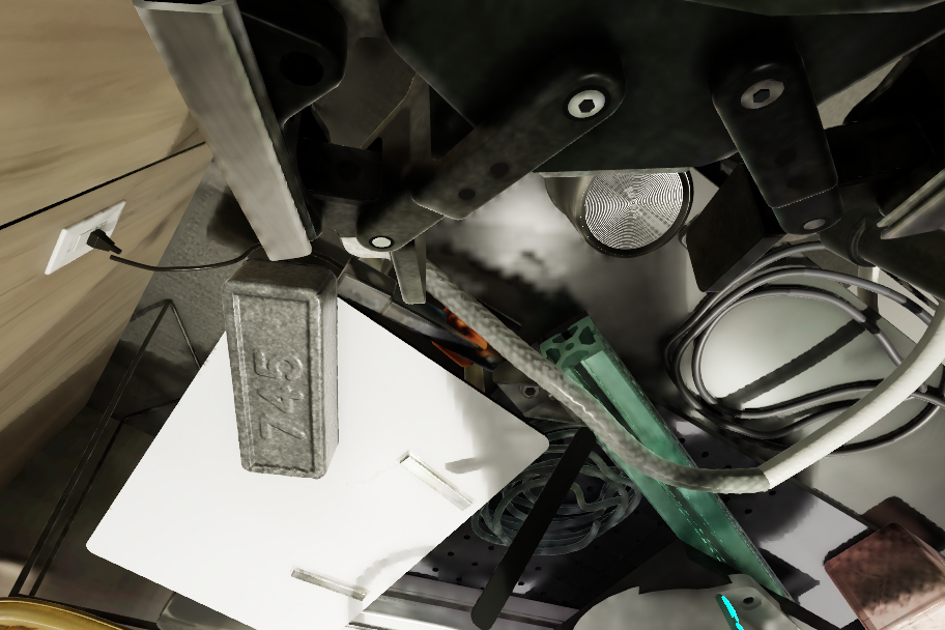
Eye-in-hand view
**How wide must the gripper open to fit around the dark grey oblong block at [270, 311] (cm)? Roughly is fine.**
approx. 6 centimeters

**Not the pixel distance, the real one: how far is the white board at [393, 433] from the dark grey cable coil at [711, 314] (cm)? Roughly is fine.**
approx. 22 centimeters

**Which of the yellow chair and the dark grey cable coil at [711, 314] is at the front, depth-wise?**
the dark grey cable coil

